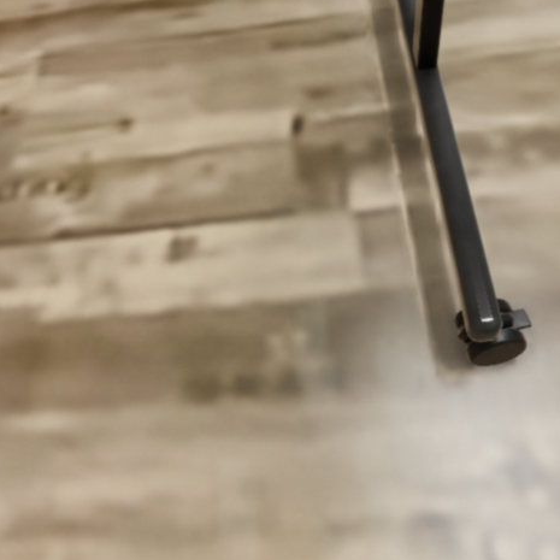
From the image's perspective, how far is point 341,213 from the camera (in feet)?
2.292

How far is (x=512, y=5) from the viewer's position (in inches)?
32.34

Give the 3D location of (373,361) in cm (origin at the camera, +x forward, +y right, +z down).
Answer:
(62.0, 8.1, 6.9)

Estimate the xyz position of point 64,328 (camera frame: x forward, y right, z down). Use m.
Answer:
(0.667, -0.212, 0.045)

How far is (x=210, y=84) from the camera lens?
0.810m

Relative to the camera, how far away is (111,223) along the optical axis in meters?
0.723

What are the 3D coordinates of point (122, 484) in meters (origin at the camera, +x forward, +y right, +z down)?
(0.591, -0.134, 0.168)

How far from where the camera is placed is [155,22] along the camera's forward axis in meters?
0.880

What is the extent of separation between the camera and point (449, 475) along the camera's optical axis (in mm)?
570

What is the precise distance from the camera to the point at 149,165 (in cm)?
75.7

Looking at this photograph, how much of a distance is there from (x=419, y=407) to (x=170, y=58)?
20.78 inches

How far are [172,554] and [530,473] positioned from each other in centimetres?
28.6

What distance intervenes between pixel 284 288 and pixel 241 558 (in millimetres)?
234

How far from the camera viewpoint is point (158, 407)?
2.032ft

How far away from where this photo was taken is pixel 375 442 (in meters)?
0.587

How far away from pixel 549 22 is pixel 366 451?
55.9 cm
